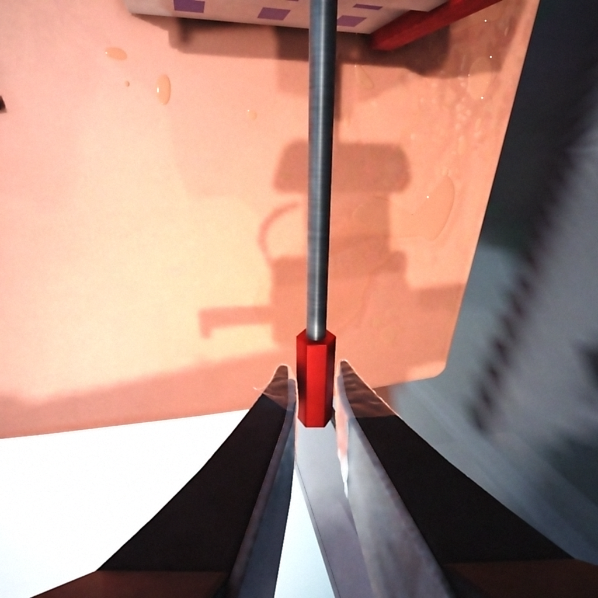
Tell me how far it is between the rod @ (319, 400) and point (292, 12).
1) 9.8 cm 2) 17.5 cm
=> 2
Of point (160, 266) and the rod @ (319, 400), which sits deeper in the scene?
1) point (160, 266) 2) the rod @ (319, 400)
=> 1
Taking 50 cm as the threshold, is point (152, 393) beyond it from the camera?
1) Yes 2) No
=> 2
Tell me the distance between point (233, 22) and point (152, 393).
1) 22.7 cm 2) 14.3 cm
=> 1
What is the depth value of point (127, 246)?
1) 85.5 cm 2) 20.7 cm 3) 173.5 cm 4) 42.1 cm
=> 2
Point (13, 103) and point (187, 298): distance?
1) 23.1 cm 2) 12.7 cm
=> 2
Which of point (292, 12) and point (187, 298) is at the greater distance from the camera?
1) point (292, 12) 2) point (187, 298)
=> 2
Give me the range from the camera to point (233, 22).
1) 28.0 cm 2) 11.6 cm 3) 18.0 cm
=> 3
